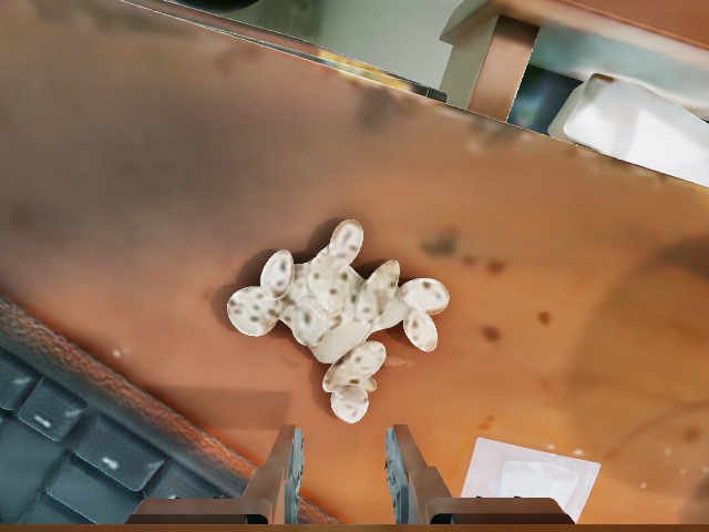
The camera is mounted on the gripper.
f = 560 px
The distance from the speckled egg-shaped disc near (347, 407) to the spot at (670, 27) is 172 mm.
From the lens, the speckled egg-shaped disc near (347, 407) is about 205 mm away.
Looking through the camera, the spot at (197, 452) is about 197 mm away.
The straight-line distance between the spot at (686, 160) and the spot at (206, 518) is 263 mm.
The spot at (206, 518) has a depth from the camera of 107 mm.
